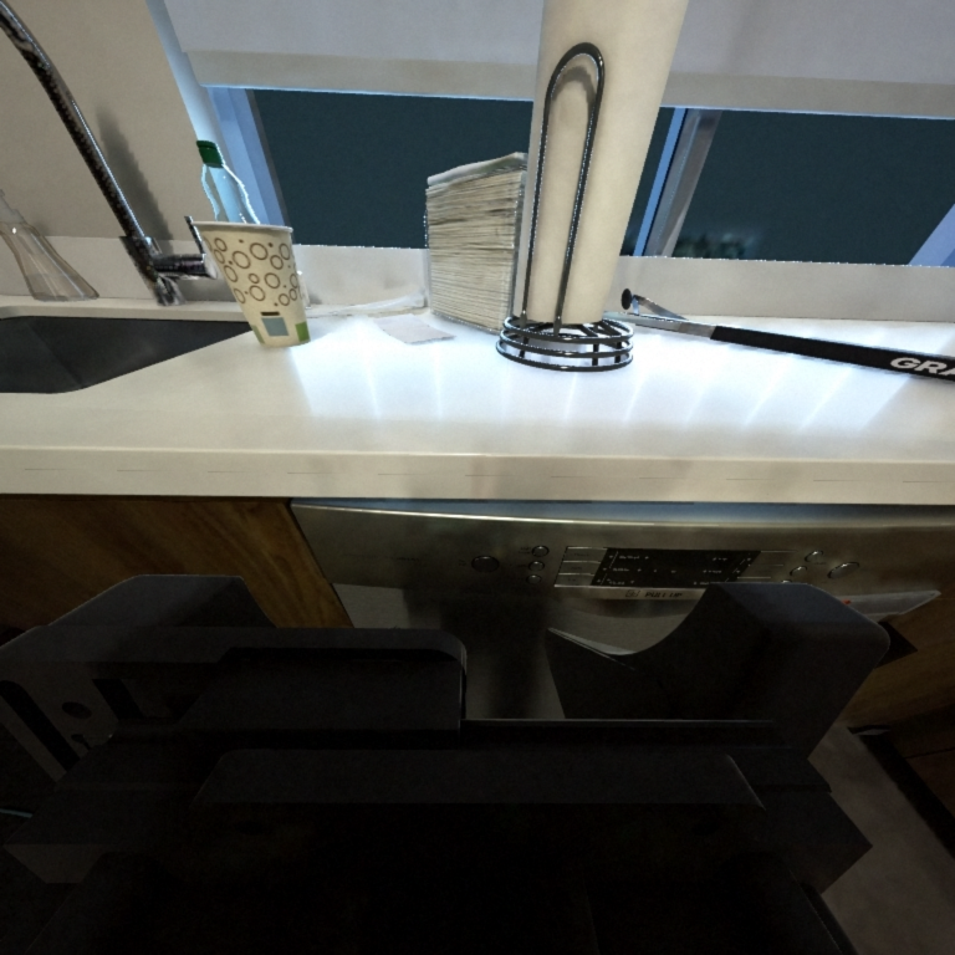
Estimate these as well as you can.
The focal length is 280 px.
How much space is there between your fingertips and the wire paper towel holder at (x=549, y=336) in m? Use a full sentence.
The distance separating the wire paper towel holder at (x=549, y=336) from the fingertips is 0.283 metres.
What left/right and up/down correction puts the patterned paper cup at (x=267, y=301) dead ahead of the jaws in m? Use a full sentence.
Centering the claw on the patterned paper cup at (x=267, y=301) means moving it 0.230 metres left and 0.198 metres up.
How far do I shift left or right to line up with the spot at pixel (x=563, y=215) in m? Use a full sentence.
Measured sideways from the fingers, the position of the spot at pixel (x=563, y=215) is 0.080 metres right.
In the direction the gripper is pointing, how far off is the patterned paper cup at (x=267, y=301) in m? Use a full sentence.
The gripper's remaining advance to be level with the patterned paper cup at (x=267, y=301) is 0.259 metres.
How far from the tips of my gripper is the spot at pixel (x=529, y=313) in m? Use a full sentence.
The separation between the fingertips and the spot at pixel (x=529, y=313) measures 0.313 metres.
How far is the spot at pixel (x=689, y=567) from the end of the gripper fingers in m? Use a full sentence.
The spot at pixel (x=689, y=567) is located 0.190 metres from the end effector's fingertips.
